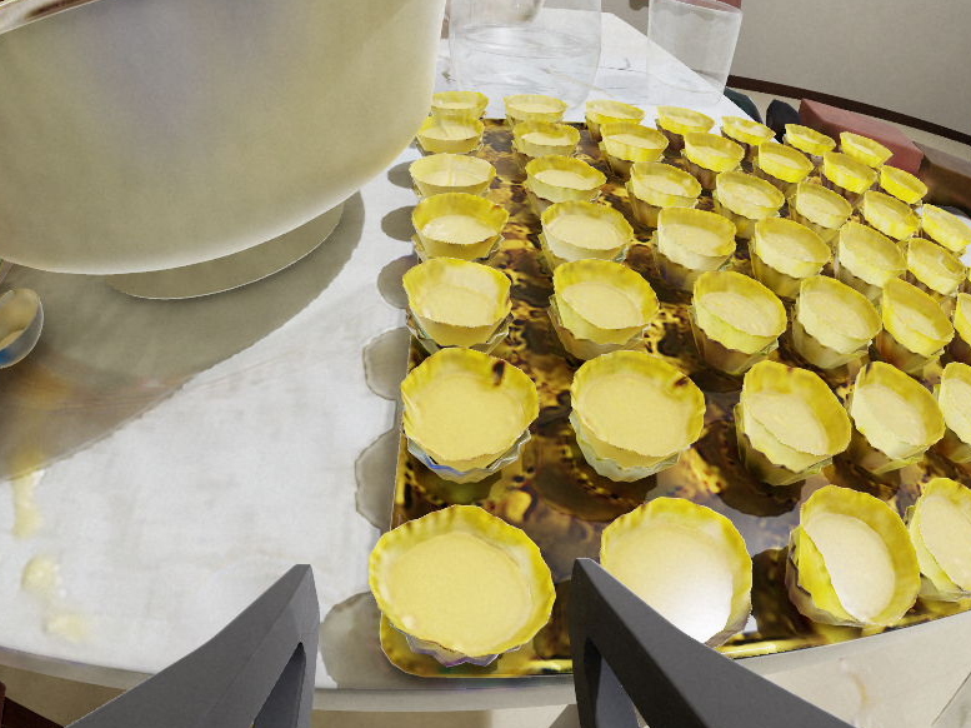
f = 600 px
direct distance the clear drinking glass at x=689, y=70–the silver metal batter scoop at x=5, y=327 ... 50.6cm
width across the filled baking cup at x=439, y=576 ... 3.9cm
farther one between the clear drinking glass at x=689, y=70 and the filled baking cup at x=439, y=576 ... the clear drinking glass
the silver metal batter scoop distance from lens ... 24.4cm
